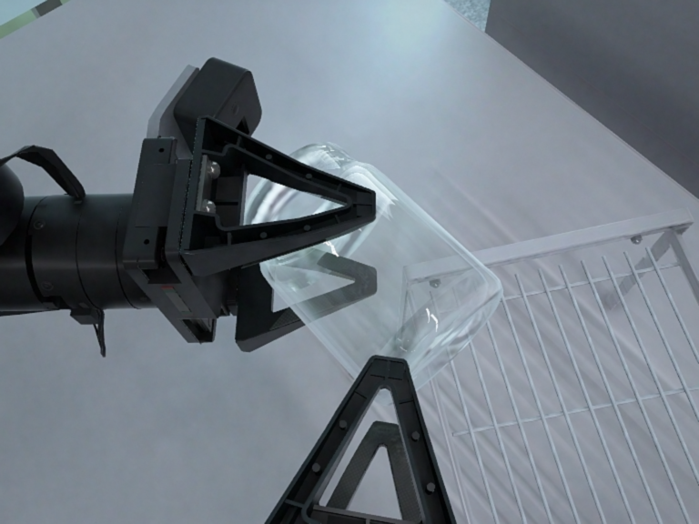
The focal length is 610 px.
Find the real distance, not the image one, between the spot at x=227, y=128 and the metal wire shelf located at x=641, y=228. I'd say 33.1 centimeters.
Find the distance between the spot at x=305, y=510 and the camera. Around 19.3 centimeters.
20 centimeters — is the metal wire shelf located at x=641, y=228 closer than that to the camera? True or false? False
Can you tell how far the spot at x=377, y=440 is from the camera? Roughly 31.5 centimeters.
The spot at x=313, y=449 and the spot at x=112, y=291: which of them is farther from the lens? The spot at x=112, y=291 is further away.
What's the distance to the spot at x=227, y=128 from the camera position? Roughly 26.1 centimeters from the viewpoint.
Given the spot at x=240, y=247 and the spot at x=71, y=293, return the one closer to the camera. The spot at x=240, y=247 is the nearer one.
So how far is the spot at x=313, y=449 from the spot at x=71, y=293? Around 14.6 centimeters.
